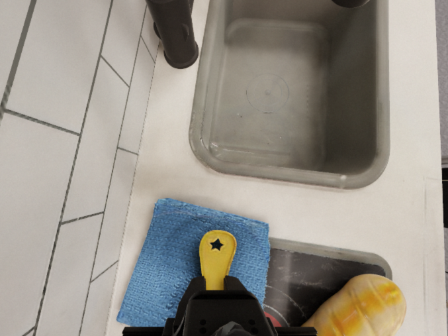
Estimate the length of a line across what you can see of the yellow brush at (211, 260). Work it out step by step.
True size: about 2.6 cm
Edges: (199, 260), (232, 260)
Size in the image = 232 - 199 = 33 px
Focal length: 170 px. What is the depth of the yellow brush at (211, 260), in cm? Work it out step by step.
Distance from the camera = focal length * true size / size in the image = 170 * 2.6 / 33 = 13.4 cm
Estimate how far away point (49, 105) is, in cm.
7.9
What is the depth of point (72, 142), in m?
0.09
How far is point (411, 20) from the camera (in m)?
0.17
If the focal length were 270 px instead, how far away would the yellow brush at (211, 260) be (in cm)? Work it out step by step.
Distance from the camera = focal length * true size / size in the image = 270 * 2.6 / 33 = 21.3 cm
